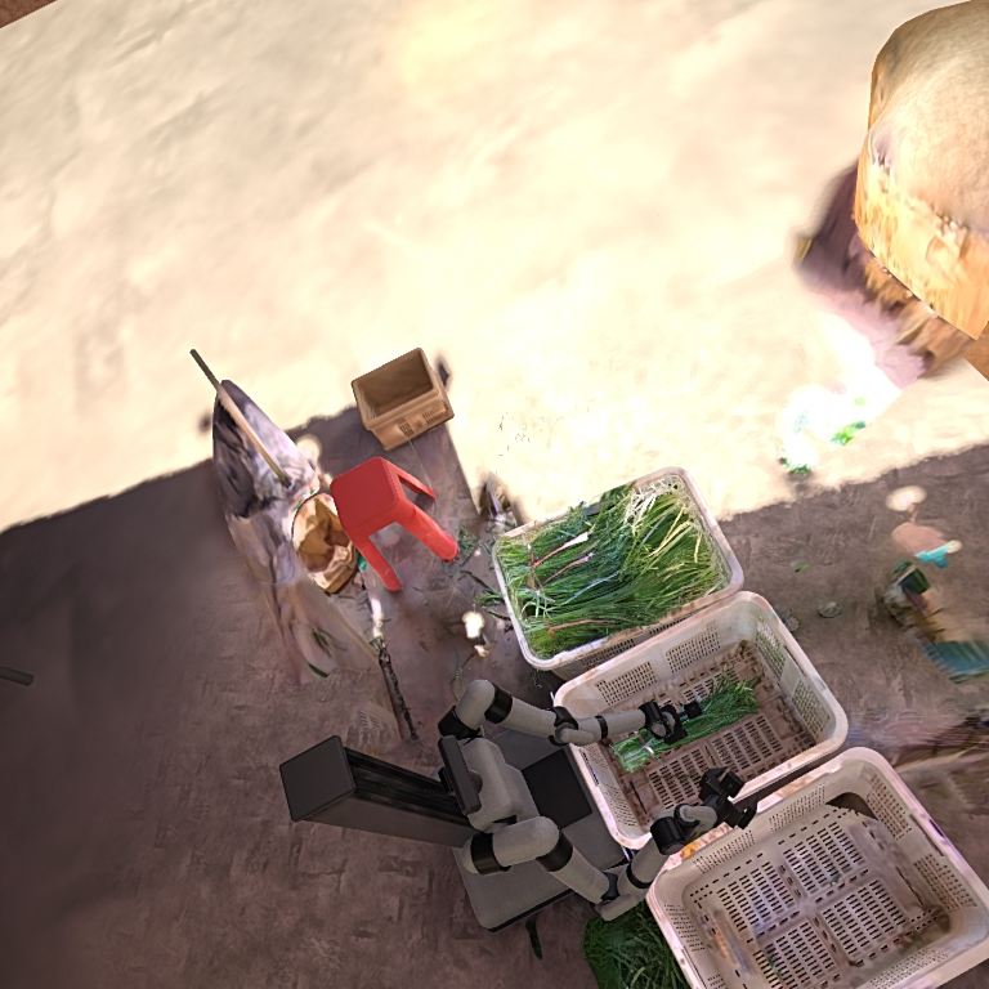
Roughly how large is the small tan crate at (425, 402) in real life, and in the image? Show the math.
True size ≈ 33.3 cm
Edges: (383, 364), (418, 435)
Apparent size = √((418 − 383)² + (435 − 364)²) = 79 px
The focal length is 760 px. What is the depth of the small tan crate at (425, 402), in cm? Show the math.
Depth = focal length × true size / apparent size = 760 × 33.3 / 79 = 320.4 cm
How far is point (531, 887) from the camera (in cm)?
213.0
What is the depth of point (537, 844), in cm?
168.9
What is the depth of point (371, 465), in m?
2.695
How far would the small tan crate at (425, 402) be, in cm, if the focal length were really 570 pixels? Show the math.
Depth = focal length × true size / apparent size = 570 × 33.3 / 79 = 240.3 cm
